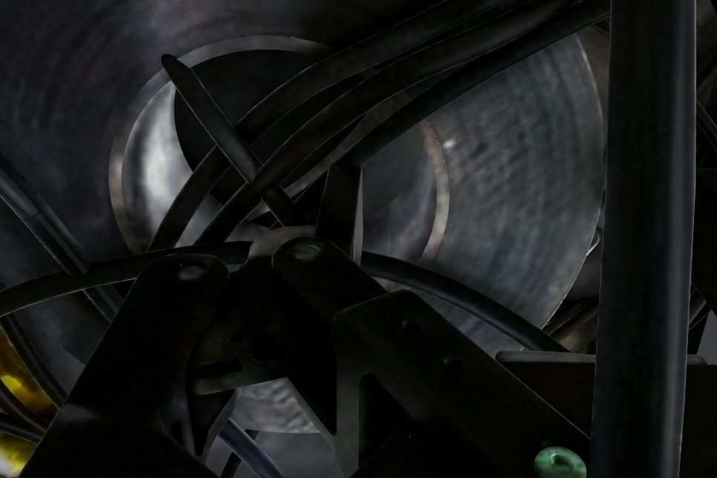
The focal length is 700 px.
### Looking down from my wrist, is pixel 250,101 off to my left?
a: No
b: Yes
b

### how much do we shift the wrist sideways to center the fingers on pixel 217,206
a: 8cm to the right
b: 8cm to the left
b

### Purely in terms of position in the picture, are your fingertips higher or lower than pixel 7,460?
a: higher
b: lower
a

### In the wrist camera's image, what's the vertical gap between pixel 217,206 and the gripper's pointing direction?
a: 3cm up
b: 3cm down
b

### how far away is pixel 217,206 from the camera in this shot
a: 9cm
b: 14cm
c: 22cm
c

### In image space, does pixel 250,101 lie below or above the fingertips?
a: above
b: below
a

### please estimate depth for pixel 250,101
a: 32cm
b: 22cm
b

